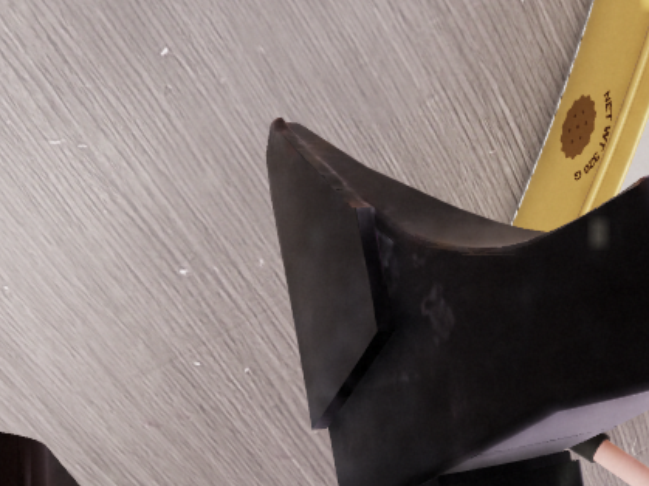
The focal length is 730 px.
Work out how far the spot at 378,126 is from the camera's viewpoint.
293 millimetres
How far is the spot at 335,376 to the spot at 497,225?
39 millimetres
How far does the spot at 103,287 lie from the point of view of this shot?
300 millimetres
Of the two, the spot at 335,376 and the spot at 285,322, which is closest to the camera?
The spot at 335,376
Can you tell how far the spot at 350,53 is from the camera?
276 millimetres
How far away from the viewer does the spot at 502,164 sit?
314 millimetres
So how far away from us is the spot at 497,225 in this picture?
90 millimetres
